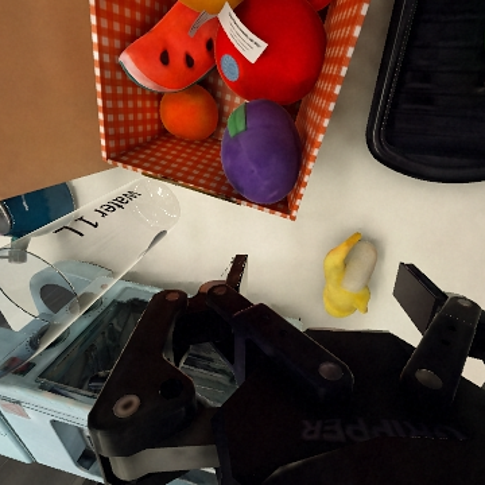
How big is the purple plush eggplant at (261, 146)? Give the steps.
True size ≈ 8.2 cm
Endpoints: (261, 98), (261, 203)
Size in the image = 203 - 98 = 105 px
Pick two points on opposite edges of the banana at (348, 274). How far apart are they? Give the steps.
True size ≈ 5.3 cm
Endpoints: (325, 274), (371, 274)
Size in the image = 371 - 325 = 46 px
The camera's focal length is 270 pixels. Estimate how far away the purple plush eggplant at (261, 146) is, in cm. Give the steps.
Depth = focal length · true size / size in the image = 270 · 8.2 / 105 = 21.1 cm
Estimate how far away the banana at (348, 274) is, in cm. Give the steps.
Depth = focal length · true size / size in the image = 270 · 5.3 / 46 = 31.1 cm
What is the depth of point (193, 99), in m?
0.256
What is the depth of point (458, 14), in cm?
22.2
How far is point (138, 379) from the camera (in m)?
0.072
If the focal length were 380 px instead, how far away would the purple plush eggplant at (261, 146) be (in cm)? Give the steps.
Depth = focal length · true size / size in the image = 380 · 8.2 / 105 = 29.7 cm
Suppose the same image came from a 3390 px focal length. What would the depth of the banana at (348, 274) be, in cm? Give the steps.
Depth = focal length · true size / size in the image = 3390 · 5.3 / 46 = 390.6 cm
